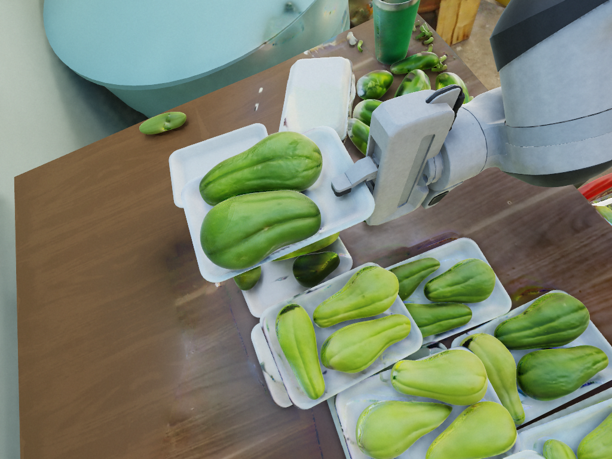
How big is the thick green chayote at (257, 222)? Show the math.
True span ≈ 12.2 cm
Opposite edges: (203, 250), (309, 197)
Apparent span = sqrt((309 - 203)^2 + (250 - 197)^2) = 119 px
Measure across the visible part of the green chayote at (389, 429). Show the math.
True span ≈ 9.7 cm
Opposite edges: (355, 429), (433, 429)
Apparent span = 433 - 355 = 78 px
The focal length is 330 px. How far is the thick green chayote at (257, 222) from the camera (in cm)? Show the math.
Distance = focal length * true span / apparent span = 330 * 12.2 / 119 = 33.8 cm
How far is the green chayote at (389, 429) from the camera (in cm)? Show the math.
Distance = focal length * true span / apparent span = 330 * 9.7 / 78 = 41.0 cm
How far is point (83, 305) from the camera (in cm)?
65.2
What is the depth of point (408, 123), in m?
0.288
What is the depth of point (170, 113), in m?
0.761
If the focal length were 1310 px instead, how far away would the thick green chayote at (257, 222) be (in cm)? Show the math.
Distance = focal length * true span / apparent span = 1310 * 12.2 / 119 = 134.3 cm
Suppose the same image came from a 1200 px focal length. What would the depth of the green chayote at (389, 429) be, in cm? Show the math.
Distance = focal length * true span / apparent span = 1200 * 9.7 / 78 = 149.2 cm
